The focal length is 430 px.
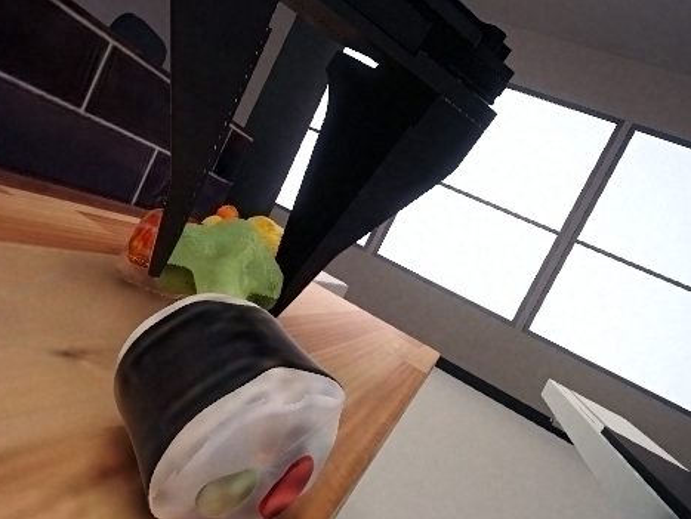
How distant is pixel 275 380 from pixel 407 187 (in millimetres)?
74

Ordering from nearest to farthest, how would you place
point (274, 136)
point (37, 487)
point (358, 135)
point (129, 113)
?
point (37, 487), point (358, 135), point (129, 113), point (274, 136)

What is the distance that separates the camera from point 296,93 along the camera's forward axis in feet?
1.336

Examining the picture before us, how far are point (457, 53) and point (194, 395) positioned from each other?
10.2 centimetres

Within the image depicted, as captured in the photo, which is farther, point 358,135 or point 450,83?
point 358,135

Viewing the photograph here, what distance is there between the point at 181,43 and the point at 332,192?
0.189 ft

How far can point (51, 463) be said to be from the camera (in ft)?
0.223

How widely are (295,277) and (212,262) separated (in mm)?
24

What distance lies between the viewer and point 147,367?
2.70 inches

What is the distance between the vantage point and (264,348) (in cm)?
6.9

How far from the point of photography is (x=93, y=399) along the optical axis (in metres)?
0.088

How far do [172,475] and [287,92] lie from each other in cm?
40.2

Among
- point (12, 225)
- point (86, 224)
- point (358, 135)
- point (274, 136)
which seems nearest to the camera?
point (358, 135)

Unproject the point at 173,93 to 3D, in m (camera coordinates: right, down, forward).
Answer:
(-0.037, -0.036, 0.093)

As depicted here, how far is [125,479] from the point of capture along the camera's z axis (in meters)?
0.072

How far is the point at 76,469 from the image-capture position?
6.9 centimetres

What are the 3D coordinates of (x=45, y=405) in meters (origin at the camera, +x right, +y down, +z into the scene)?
(-0.056, 0.027, 0.079)

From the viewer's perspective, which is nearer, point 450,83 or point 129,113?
point 450,83

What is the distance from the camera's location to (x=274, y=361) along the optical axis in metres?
0.066

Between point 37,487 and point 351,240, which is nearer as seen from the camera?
point 37,487

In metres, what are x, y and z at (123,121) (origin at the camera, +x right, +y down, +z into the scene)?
(-0.148, -0.092, 0.285)

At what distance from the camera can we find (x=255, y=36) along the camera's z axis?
0.091 meters

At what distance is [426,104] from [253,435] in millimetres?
89
